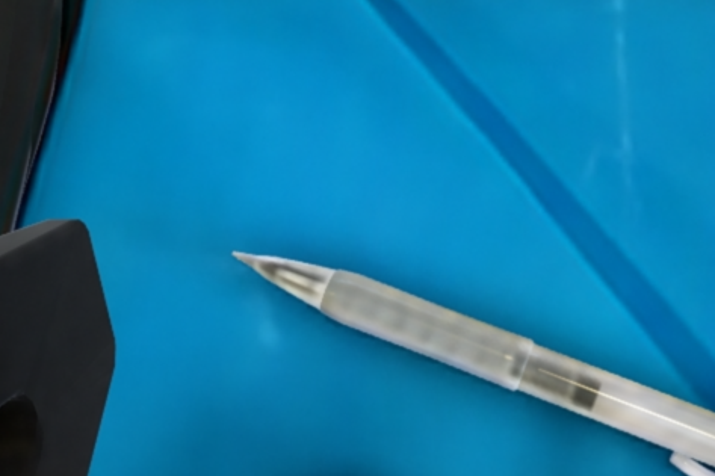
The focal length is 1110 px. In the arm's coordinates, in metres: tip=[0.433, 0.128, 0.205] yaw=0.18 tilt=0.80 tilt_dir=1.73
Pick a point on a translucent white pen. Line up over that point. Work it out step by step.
Translucent white pen: pixel (408, 321)
Spot straight below the gripper: (485, 391)
Gap right in the picture ≈ -0.014 m
Gap up in the picture ≈ 0.012 m
Picture right, in the arm's axes = (cos(yaw), sin(yaw)) = (cos(0.18), sin(0.18)) = (0.984, 0.179)
Picture up, in the arm's axes = (-sin(yaw), cos(yaw)) = (-0.179, 0.984)
Move = gap right × picture right + gap up × picture up = -0.014 × (0.984, 0.179) + 0.012 × (-0.179, 0.984) = (-0.016, 0.009) m
Goal = tip + move = (0.433, 0.128) + (-0.016, 0.009) = (0.417, 0.137) m
Length of the move = √((-0.016)² + 0.009²) = 0.018 m
Lined up to begin with (within 0.02 m)? 0.018 < 0.02, so yes
